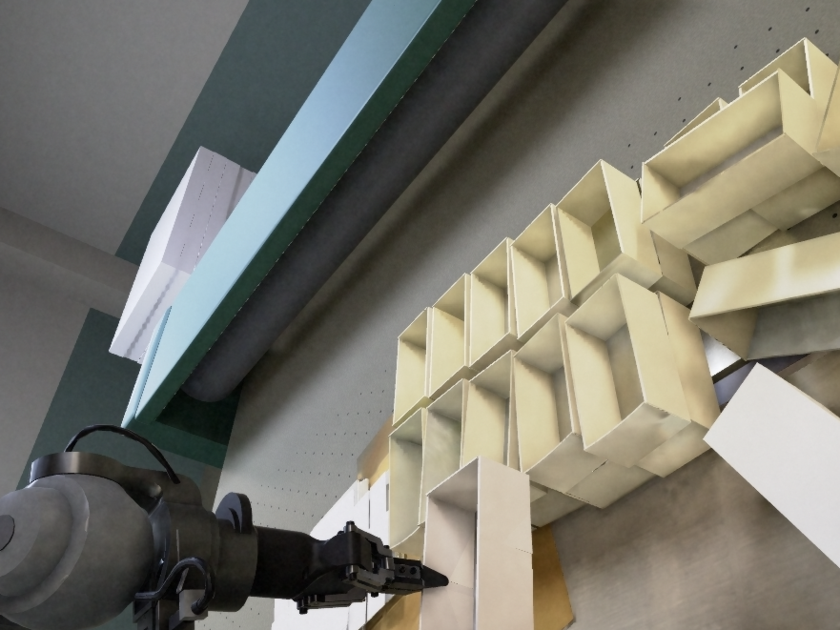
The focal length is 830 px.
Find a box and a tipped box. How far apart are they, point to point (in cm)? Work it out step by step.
Box: at (633, 390), depth ≈ 76.5 cm
Tipped box: at (830, 296), depth ≈ 68.5 cm
Difference across the image ≈ 16.9 cm
Depth difference = 76.5 - 68.5 = 8.0 cm
Total distance = √(difference across the image² + depth difference²) = √(16.9² + 8.0²) = 18.7 cm
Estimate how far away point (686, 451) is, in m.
0.74
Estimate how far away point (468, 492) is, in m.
0.72
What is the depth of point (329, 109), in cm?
150.6
